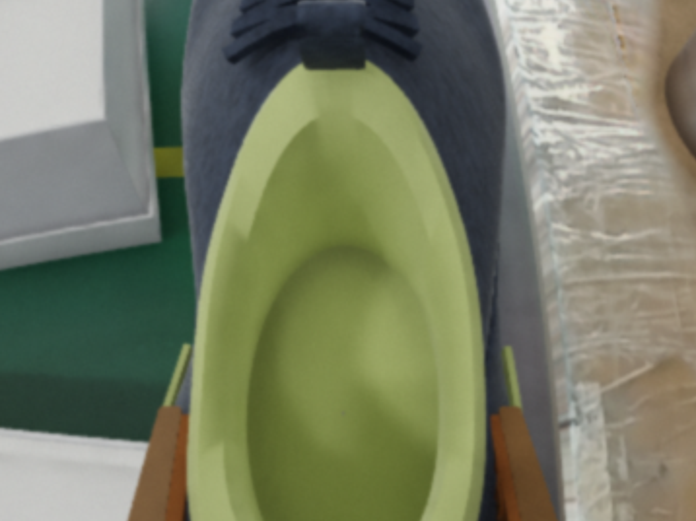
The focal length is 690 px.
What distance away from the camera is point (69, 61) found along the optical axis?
1.334 ft

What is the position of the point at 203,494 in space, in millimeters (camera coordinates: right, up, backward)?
(-23, -37, -102)

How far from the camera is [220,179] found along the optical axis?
13.1 cm

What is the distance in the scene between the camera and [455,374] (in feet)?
0.409

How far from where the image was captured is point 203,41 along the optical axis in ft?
0.589

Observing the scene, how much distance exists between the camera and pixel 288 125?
11.6cm

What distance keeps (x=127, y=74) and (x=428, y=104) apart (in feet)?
0.825

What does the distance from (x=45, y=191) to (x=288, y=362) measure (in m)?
0.185

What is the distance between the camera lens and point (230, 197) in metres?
0.123

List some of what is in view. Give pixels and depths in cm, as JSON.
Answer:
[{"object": "navy shoe", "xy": [389, 144], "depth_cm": 11.7}]

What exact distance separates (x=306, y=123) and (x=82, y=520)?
0.912ft

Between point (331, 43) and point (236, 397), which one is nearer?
point (331, 43)

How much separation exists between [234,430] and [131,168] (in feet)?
0.698

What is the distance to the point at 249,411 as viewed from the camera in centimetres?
17.2

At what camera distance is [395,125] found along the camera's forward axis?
0.382ft

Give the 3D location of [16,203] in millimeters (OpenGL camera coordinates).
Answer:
(-156, 30, -302)
